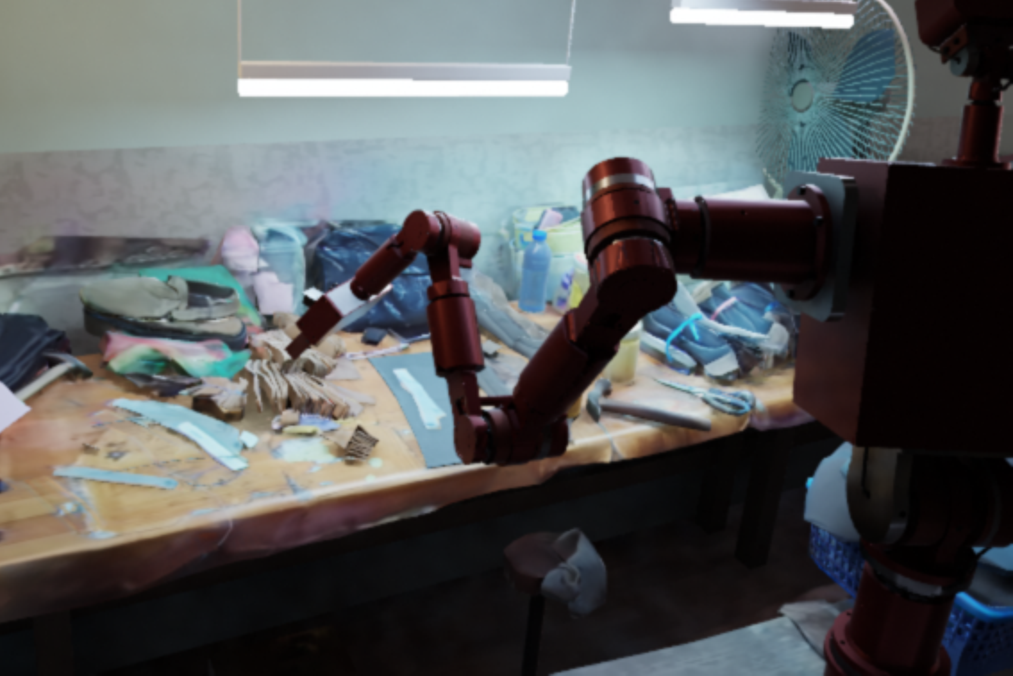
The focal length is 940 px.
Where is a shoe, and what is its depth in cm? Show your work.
Position in the image: (127, 301)
Endpoints: (80, 298), (239, 298)
Size in the image = 239 − 80 = 159 px
Physical size ≈ 28.4 cm
Distance = focal length × physical size ÷ size in the image = 940 × 28.4 ÷ 159 = 167.9 cm
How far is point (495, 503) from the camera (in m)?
2.22
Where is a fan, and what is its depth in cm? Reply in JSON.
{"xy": [828, 104], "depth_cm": 229.1}
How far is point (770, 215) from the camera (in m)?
1.00
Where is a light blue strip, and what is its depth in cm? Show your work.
Position in the image: (70, 471)
Endpoints: (57, 469), (176, 485)
Size in the image = √((176 − 57)² + (485 − 469)²) = 120 px
Physical size ≈ 18.4 cm
Distance = focal length × physical size ÷ size in the image = 940 × 18.4 ÷ 120 = 144.1 cm
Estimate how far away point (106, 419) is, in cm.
153.0
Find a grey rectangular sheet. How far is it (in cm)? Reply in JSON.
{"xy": [438, 446], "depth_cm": 151.4}
